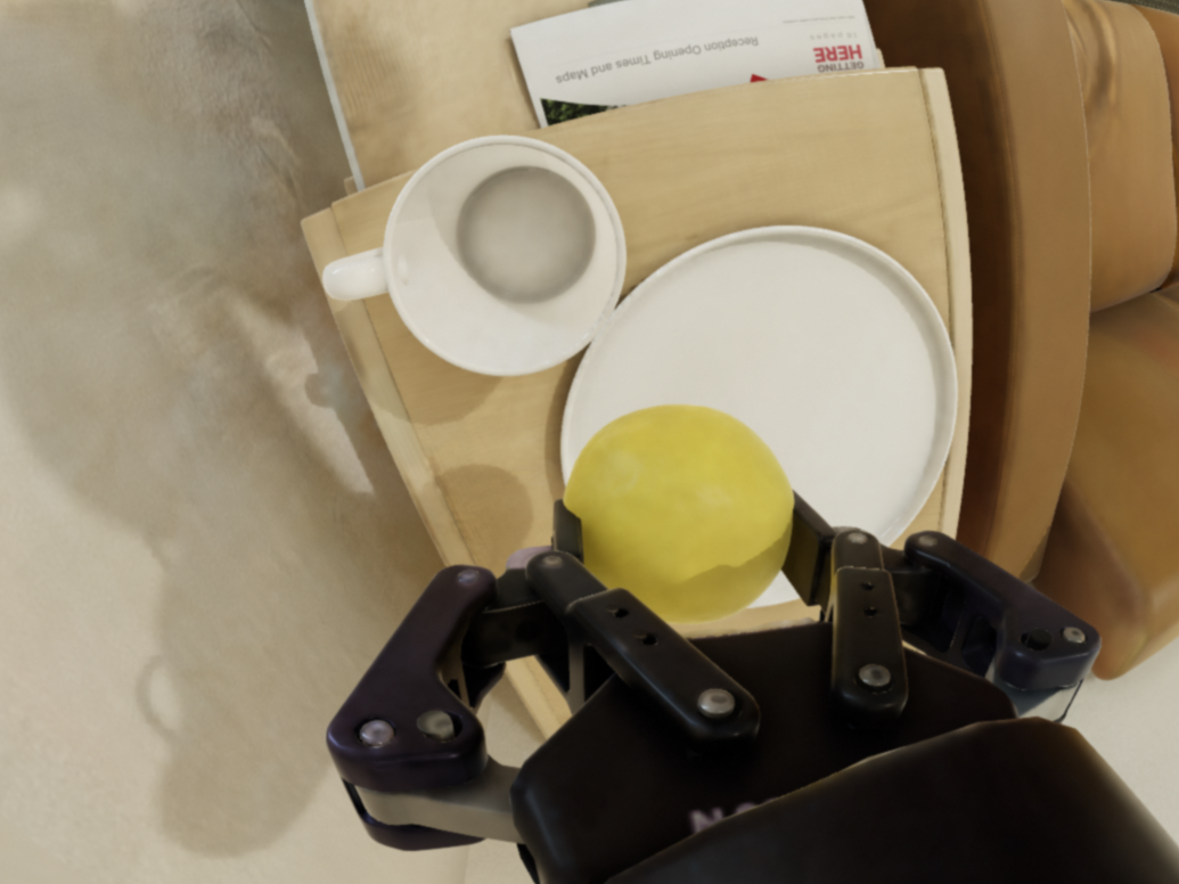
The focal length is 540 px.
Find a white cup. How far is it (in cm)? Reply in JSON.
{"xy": [548, 242], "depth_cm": 28.2}
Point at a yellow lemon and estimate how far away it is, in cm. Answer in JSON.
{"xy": [640, 491], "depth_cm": 13.4}
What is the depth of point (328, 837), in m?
0.262
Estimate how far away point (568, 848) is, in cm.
5.0
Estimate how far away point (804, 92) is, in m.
0.251
